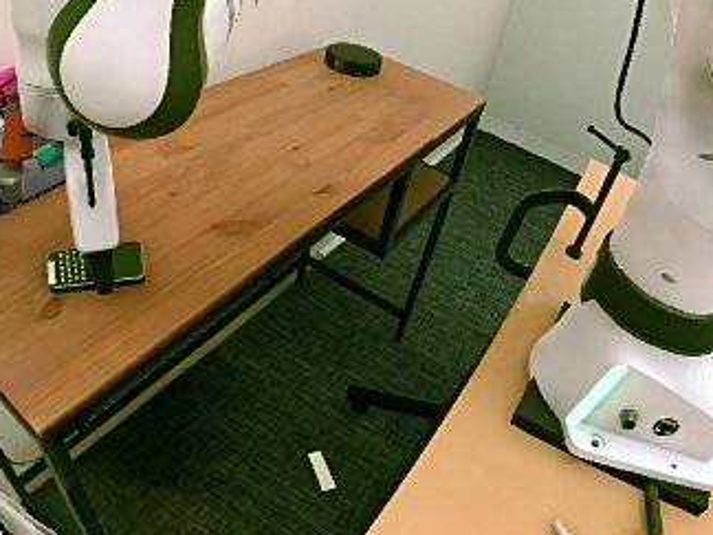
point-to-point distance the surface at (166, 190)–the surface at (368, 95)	46.8 centimeters
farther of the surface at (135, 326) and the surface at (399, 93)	the surface at (399, 93)
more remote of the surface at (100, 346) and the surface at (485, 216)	the surface at (485, 216)
